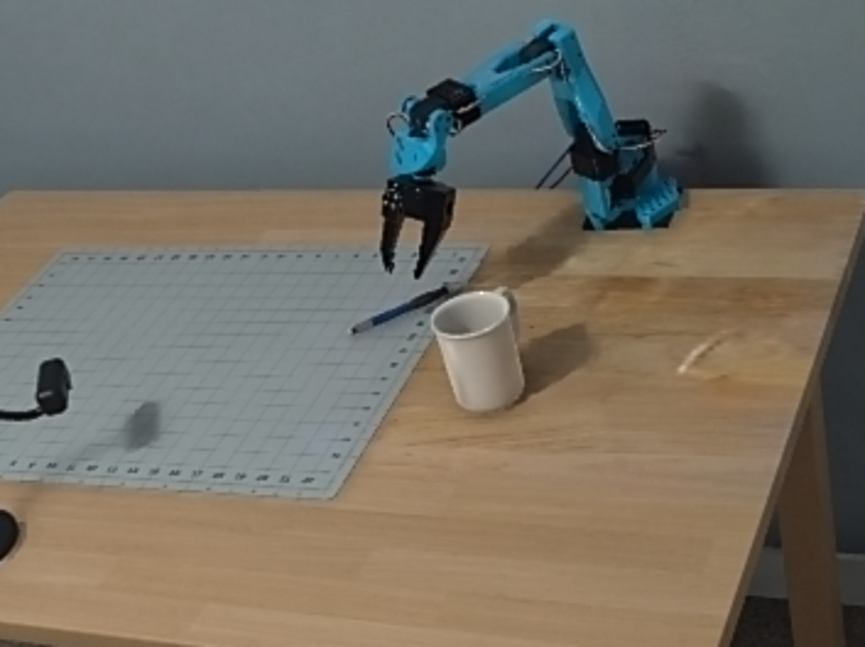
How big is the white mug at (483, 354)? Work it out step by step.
Real span ≈ 11.5 cm
Opposite edges: (468, 294), (497, 408)
Span in the image = √((497 − 468)² + (408 − 294)²) = 118 px
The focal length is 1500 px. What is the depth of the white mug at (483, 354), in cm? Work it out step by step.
Depth = focal length × real span / span in the image = 1500 × 11.5 / 118 = 146.2 cm
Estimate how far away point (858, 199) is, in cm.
162.6
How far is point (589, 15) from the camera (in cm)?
174.7
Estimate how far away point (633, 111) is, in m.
1.81
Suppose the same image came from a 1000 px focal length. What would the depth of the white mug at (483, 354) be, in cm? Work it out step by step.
Depth = focal length × real span / span in the image = 1000 × 11.5 / 118 = 97.5 cm
